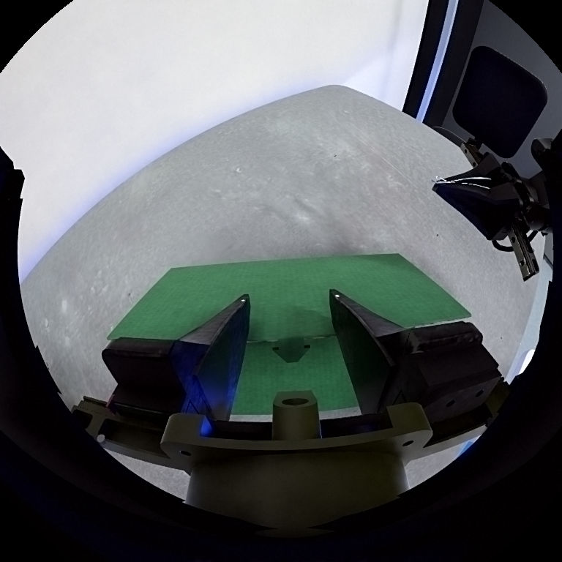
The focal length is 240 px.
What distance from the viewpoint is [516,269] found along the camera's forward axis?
0.31 m

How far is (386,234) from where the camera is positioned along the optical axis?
1.137ft

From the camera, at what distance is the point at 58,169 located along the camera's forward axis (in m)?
0.30

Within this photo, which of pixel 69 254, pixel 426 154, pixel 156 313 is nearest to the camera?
pixel 156 313

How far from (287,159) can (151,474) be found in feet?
1.86

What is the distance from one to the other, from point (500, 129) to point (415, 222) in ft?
4.33

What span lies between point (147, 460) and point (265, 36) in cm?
71.7

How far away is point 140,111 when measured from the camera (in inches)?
13.83

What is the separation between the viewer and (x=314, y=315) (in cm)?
14.4

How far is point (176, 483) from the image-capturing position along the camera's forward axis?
0.698ft

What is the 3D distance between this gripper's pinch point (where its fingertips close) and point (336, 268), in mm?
94

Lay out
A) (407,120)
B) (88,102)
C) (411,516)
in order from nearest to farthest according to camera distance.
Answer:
1. (411,516)
2. (88,102)
3. (407,120)

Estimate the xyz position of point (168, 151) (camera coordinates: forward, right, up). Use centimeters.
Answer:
(46.9, -26.5, 30.5)

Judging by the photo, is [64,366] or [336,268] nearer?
[336,268]

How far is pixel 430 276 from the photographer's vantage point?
1.032ft

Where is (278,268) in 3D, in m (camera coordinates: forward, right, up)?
(0.228, -0.002, 0.011)

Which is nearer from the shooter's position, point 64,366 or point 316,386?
point 316,386

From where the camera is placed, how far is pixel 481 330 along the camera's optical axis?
0.27 meters

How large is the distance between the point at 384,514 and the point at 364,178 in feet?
1.52

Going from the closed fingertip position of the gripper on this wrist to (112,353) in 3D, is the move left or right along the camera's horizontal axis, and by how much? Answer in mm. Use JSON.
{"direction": "left", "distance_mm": 57}

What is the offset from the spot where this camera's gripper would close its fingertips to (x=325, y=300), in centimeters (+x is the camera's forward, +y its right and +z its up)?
(2.3, 2.5, -0.1)

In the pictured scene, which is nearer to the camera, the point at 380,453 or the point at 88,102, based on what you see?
the point at 380,453

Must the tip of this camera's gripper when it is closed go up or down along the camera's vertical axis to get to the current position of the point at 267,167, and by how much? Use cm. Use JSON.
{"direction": "up", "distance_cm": 22.6}

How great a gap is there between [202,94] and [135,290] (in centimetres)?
45.2

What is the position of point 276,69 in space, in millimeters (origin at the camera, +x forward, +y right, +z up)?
(467, -11, 562)

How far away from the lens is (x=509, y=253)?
1.067ft
